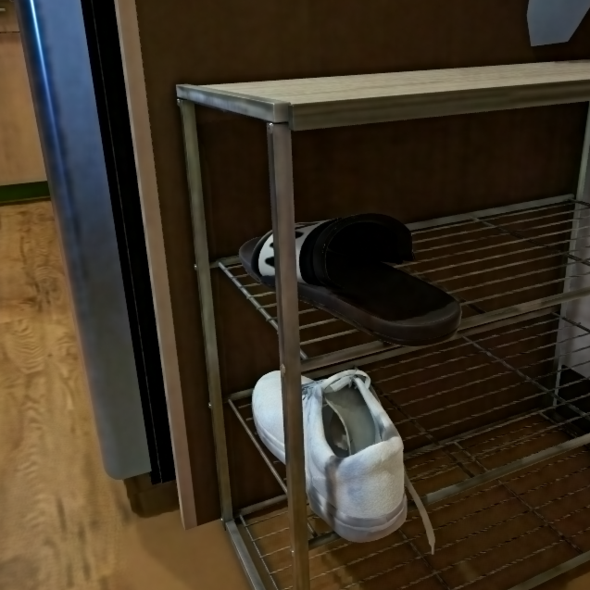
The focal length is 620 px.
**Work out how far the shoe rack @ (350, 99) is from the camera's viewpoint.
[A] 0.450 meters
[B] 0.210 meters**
[A] 0.450 meters

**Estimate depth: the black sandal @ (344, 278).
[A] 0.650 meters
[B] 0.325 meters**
[A] 0.650 meters

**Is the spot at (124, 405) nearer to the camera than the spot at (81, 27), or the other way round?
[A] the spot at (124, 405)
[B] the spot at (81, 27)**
[B] the spot at (81, 27)

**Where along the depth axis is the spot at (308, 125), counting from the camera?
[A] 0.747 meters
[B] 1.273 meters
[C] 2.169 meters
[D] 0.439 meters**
[D] 0.439 meters

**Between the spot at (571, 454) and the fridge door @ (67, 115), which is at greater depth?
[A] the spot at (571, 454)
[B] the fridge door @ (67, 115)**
[A] the spot at (571, 454)

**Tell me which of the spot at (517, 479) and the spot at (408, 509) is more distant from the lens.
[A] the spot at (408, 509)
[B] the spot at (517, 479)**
[B] the spot at (517, 479)

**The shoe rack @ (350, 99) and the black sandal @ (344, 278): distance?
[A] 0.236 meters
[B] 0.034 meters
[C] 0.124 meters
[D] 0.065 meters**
[A] 0.236 meters

